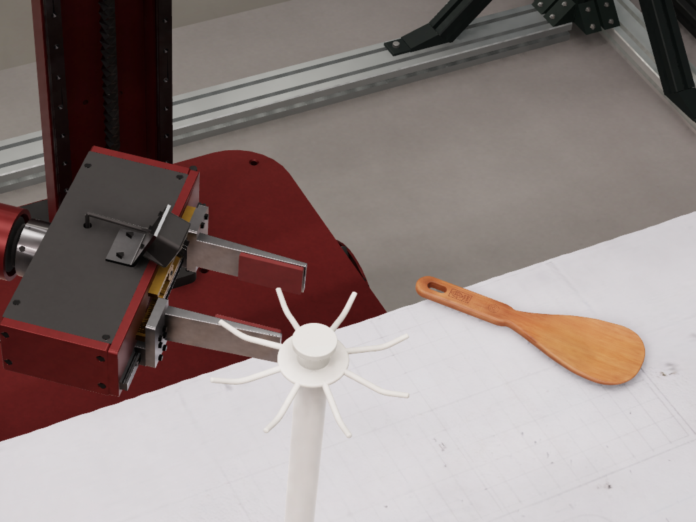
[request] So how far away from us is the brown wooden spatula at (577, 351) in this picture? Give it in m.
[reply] 1.47m
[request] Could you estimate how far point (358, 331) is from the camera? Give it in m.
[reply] 1.47m
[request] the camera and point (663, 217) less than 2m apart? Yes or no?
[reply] no
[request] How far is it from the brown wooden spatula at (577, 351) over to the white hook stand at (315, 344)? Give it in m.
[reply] 0.63m
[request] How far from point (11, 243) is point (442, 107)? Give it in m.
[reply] 1.81m
